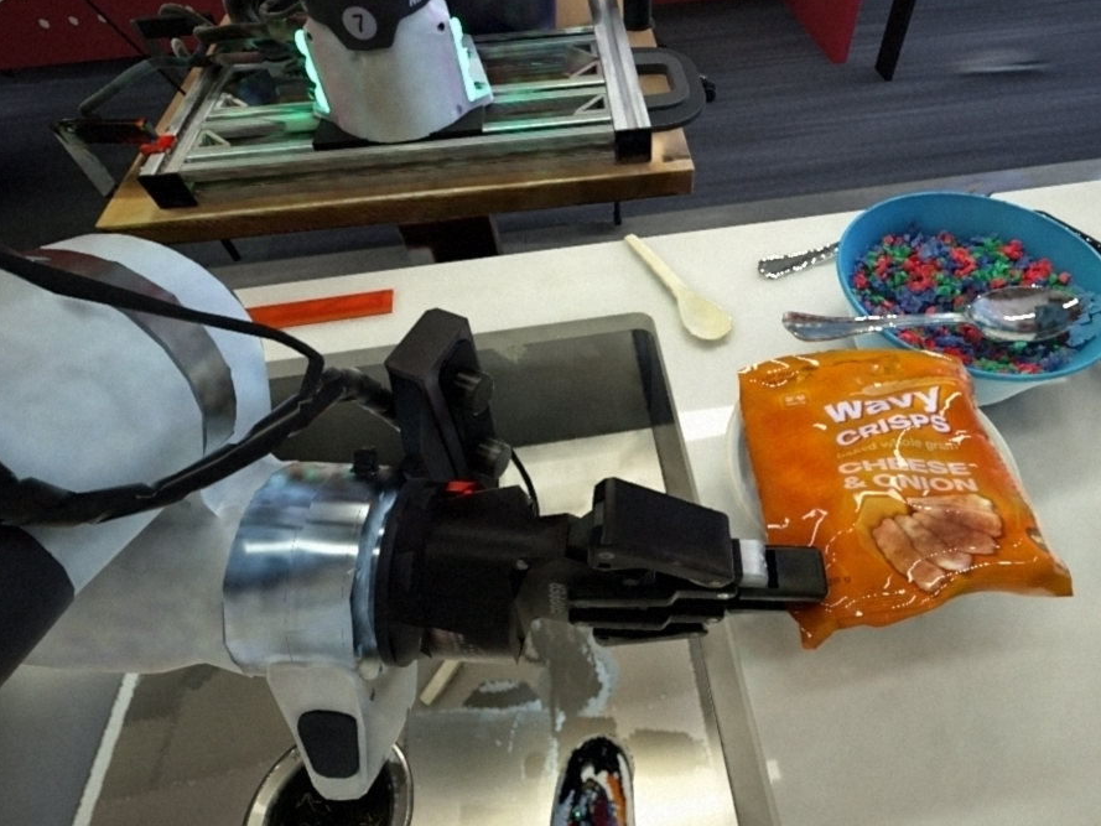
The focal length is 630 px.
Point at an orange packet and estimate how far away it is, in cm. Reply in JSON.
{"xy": [928, 521], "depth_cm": 27.1}
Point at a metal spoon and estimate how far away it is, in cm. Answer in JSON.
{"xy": [1016, 302], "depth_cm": 42.2}
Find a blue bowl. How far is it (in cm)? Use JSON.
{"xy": [1055, 249], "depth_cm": 43.8}
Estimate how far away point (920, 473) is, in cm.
28.7
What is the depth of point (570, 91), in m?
0.683
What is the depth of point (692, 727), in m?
0.462
